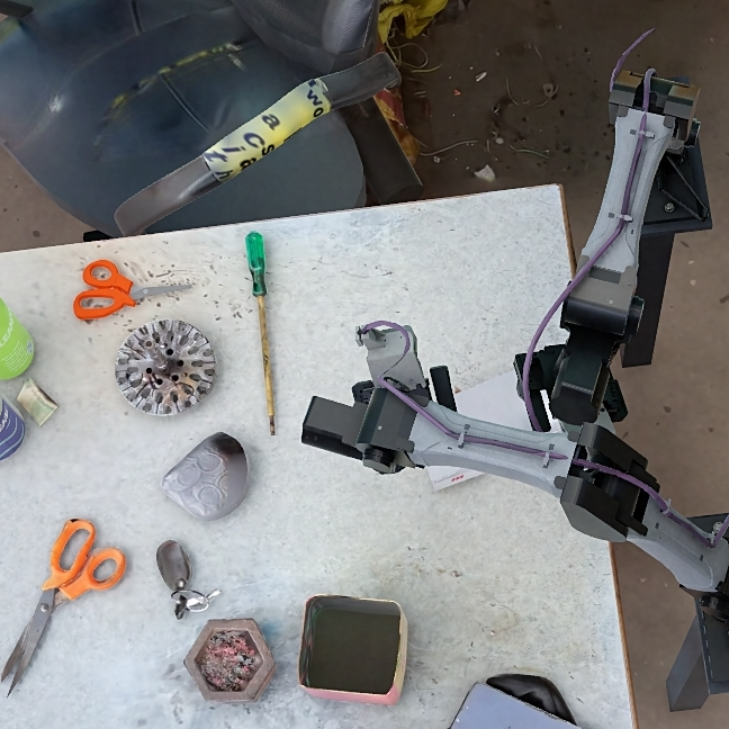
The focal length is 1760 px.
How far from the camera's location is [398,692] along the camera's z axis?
7.093 ft

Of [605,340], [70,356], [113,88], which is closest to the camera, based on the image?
[605,340]

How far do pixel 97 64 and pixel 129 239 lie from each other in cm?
52.5

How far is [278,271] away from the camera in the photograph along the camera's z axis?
94.03 inches

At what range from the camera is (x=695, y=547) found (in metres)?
1.985

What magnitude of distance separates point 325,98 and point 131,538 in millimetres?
714

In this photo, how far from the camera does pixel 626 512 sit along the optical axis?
1.874m

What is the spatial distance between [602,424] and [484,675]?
0.373m

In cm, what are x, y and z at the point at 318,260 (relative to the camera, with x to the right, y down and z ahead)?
(-6.1, -14.1, 238.8)

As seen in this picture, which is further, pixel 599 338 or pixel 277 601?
pixel 277 601

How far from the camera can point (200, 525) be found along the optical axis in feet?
7.482

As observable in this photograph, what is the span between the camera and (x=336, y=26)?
2.594 metres

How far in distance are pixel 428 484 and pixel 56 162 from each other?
906 mm

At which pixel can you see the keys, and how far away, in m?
(169, 557), 2.259 m

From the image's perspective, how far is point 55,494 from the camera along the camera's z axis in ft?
7.590

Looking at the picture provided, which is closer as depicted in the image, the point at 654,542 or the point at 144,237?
the point at 654,542

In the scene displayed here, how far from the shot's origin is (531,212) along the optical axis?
7.816ft

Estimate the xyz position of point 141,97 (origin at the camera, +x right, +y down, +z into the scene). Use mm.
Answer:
(-353, -422, 2811)
